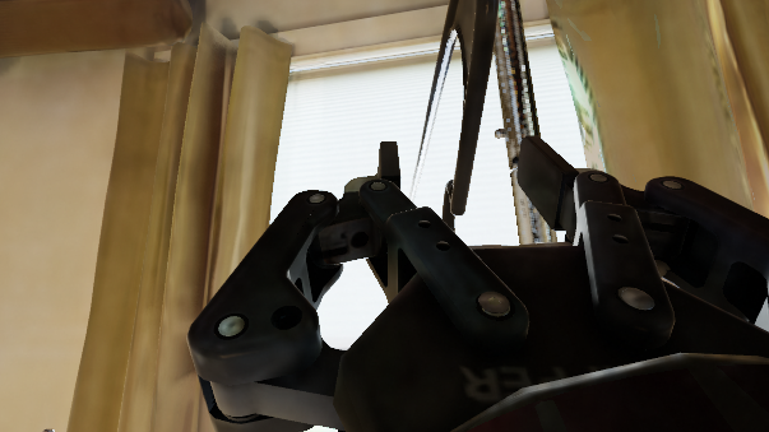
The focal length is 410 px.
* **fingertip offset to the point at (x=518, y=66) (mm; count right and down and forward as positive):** [72, -8, 145]
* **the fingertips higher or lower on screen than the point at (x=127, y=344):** higher
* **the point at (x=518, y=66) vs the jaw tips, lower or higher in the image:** higher
